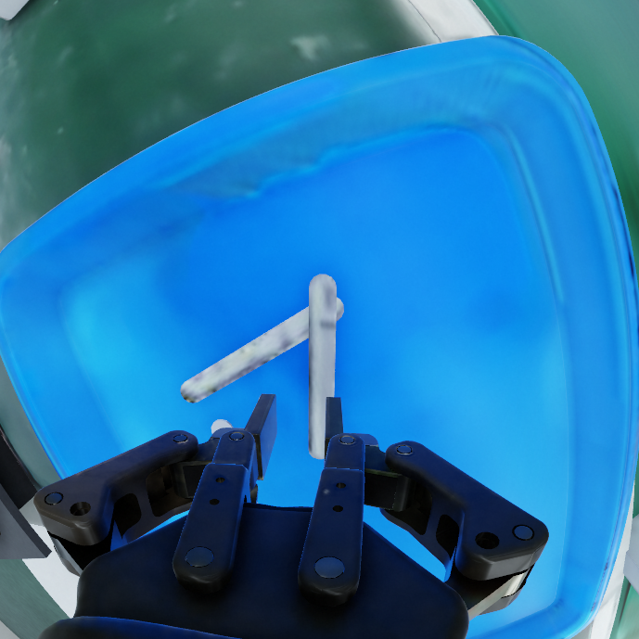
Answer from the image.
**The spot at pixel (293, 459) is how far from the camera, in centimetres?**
Somewhere near 19.2 cm.

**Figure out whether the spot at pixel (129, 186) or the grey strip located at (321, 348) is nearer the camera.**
The nearer one is the spot at pixel (129, 186).

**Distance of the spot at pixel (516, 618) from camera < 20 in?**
Yes.

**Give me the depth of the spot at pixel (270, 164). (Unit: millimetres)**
Its depth is about 147 mm.

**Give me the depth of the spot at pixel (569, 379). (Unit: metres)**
It's about 0.175 m away.

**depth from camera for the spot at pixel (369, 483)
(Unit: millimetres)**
The depth is 107 mm.

